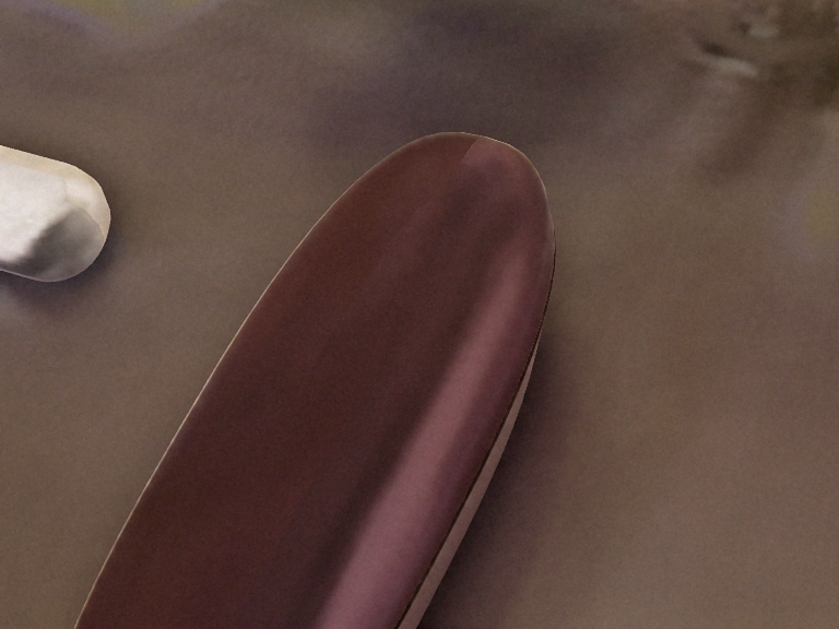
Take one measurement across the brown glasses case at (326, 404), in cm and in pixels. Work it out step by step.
Real size ≈ 5.2 cm
Endpoints: (225, 351), (486, 489)
Apparent size = sqrt((486 - 225)^2 + (489 - 351)^2) = 295 px
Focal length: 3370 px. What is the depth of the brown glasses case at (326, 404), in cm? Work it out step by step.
Depth = focal length * real size / apparent size = 3370 * 5.2 / 295 = 59.4 cm
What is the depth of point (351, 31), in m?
0.69
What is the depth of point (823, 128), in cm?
65.9
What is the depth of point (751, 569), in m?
0.60
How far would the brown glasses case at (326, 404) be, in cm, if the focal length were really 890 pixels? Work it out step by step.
Depth = focal length * real size / apparent size = 890 * 5.2 / 295 = 15.7 cm
